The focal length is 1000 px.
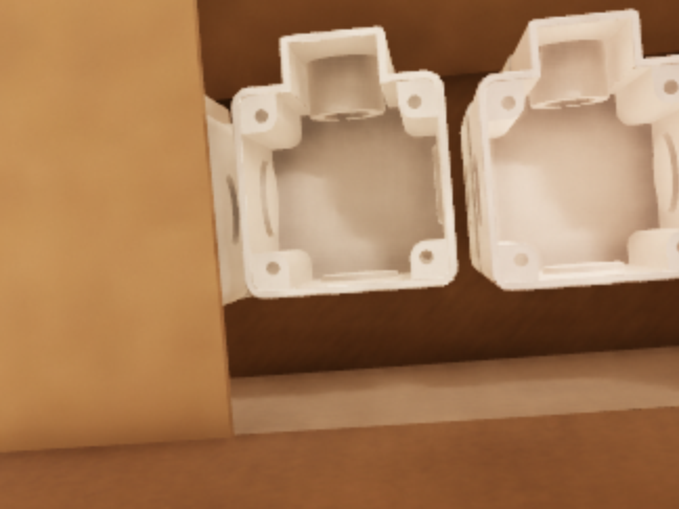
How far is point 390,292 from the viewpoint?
0.367 m

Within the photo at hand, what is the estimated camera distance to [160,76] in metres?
0.248

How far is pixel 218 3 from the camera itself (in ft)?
1.062

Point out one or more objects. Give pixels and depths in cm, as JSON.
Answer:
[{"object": "white junction box", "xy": [332, 200], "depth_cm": 31.2}]

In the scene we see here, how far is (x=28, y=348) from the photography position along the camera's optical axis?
252 mm

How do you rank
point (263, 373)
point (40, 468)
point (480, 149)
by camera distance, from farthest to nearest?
point (263, 373)
point (480, 149)
point (40, 468)

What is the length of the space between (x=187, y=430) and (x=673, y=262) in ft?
0.424

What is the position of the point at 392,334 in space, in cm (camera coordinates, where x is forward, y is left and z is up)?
(36.7, -1.9, -2.9)

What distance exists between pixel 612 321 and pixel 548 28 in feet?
0.456

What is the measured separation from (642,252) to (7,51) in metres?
0.180

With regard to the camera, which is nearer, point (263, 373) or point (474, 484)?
point (474, 484)

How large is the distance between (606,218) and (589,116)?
0.032 meters

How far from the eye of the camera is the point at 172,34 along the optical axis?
0.247 m

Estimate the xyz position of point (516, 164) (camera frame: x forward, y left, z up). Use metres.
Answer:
(0.307, -0.054, 0.028)

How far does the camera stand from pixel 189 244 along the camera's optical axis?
0.248 m

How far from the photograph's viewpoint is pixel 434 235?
310 mm

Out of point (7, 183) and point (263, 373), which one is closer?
point (7, 183)

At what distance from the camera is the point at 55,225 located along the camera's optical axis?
25.0 centimetres
